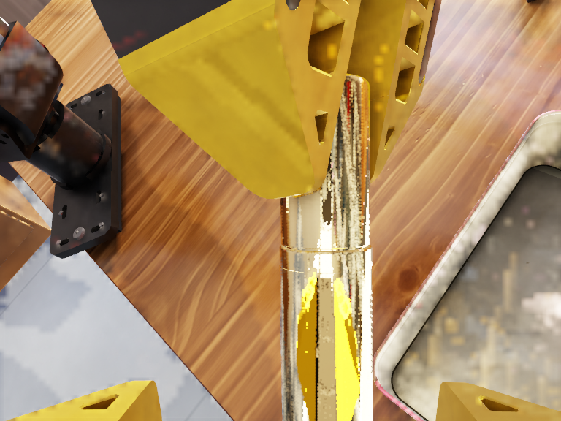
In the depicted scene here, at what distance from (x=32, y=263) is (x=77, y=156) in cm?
135.0

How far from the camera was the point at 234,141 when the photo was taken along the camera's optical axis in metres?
0.08

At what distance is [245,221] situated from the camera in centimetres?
36.1

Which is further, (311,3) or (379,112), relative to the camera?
(379,112)

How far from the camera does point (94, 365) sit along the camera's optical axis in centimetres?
125.6

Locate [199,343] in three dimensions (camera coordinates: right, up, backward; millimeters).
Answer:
(-61, -100, -327)

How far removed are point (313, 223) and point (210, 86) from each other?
35 mm

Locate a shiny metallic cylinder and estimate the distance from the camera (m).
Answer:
[331,363], 0.091 m

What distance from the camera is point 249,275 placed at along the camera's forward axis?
1.104 ft

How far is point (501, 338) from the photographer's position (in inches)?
10.04

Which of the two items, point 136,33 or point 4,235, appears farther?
point 4,235

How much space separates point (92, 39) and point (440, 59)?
45.6 centimetres

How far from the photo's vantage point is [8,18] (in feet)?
4.95

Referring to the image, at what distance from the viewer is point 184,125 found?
0.269 feet

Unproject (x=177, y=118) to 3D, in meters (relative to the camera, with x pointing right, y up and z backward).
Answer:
(-0.019, 0.017, -0.081)

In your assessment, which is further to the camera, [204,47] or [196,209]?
[196,209]

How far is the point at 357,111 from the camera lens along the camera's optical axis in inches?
3.57

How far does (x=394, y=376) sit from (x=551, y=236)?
130 mm
